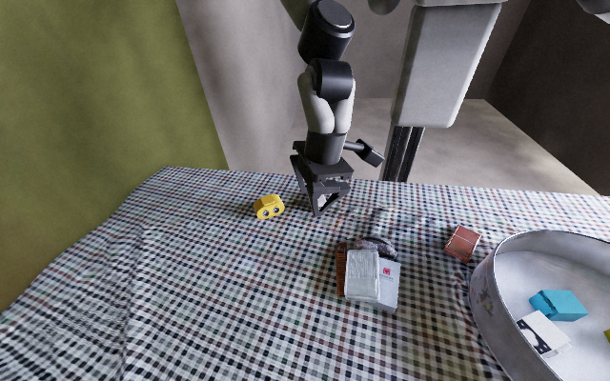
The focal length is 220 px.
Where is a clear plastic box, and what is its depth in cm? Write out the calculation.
Pixel: (363, 277)
Opposite edges: (362, 249), (362, 301)
Span in the image = 301 - 249 = 52 px
True span ≈ 8.6 cm
Distance from the camera = focal length * true span / span in the image = 220 * 8.6 / 52 = 36.4 cm
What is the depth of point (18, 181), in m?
0.388
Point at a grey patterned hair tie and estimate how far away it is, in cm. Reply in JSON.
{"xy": [385, 247], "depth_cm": 40.9}
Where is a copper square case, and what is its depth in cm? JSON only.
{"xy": [465, 245], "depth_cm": 41.6}
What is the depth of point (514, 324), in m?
0.267
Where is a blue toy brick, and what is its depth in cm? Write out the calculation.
Pixel: (559, 300)
Opposite edges: (558, 320), (559, 290)
Span in the image = sqrt((559 - 558)^2 + (320 - 290)^2) = 30 px
True span ≈ 4.2 cm
Distance from the camera = focal length * true span / span in the image = 220 * 4.2 / 30 = 30.8 cm
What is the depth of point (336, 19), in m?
0.267
